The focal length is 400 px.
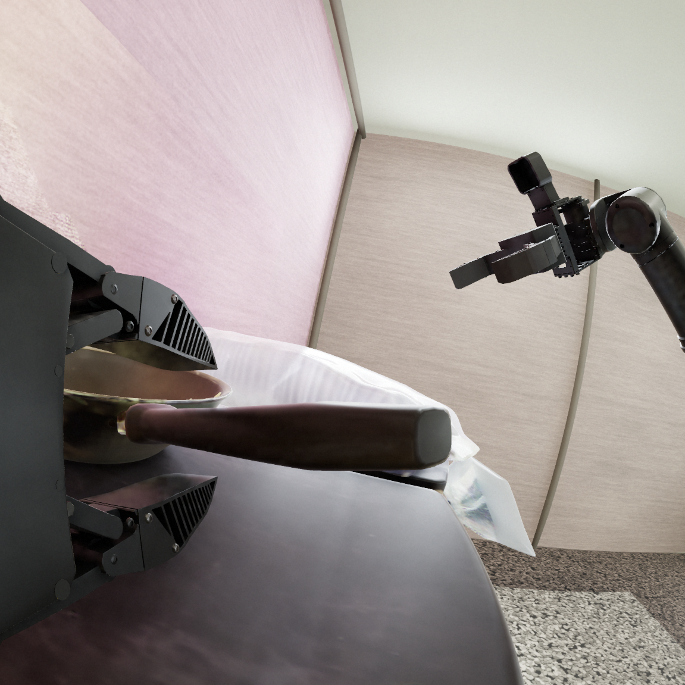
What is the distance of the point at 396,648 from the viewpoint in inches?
5.17

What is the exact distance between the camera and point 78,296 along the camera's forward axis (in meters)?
0.10

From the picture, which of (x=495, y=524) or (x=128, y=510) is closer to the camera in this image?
(x=128, y=510)

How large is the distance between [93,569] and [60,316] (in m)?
0.07

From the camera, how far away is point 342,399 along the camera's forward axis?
0.45 meters

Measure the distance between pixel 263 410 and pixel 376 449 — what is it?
4.3cm

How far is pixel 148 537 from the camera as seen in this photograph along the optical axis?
0.364ft

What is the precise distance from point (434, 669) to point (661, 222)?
0.54m

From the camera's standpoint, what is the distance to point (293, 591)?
0.16m

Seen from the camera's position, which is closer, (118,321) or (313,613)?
(118,321)

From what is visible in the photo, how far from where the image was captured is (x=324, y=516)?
260mm

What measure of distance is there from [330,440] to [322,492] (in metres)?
0.23

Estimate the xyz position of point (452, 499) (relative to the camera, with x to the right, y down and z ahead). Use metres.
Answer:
(0.138, 0.198, 0.462)

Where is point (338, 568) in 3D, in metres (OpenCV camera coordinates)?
(-0.003, 0.124, 0.194)

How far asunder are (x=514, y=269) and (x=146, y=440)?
0.38 metres

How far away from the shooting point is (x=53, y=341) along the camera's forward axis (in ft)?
0.23

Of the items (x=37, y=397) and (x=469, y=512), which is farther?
(x=469, y=512)

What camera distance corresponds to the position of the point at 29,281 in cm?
6.2

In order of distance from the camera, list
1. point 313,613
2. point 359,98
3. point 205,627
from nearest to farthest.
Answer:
point 205,627, point 313,613, point 359,98

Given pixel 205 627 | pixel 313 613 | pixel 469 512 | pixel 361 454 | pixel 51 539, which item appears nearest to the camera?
pixel 51 539

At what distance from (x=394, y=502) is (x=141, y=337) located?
261mm

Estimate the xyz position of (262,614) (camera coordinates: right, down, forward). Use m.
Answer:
(-0.035, 0.116, 0.140)

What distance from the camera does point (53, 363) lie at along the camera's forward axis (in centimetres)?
6.8
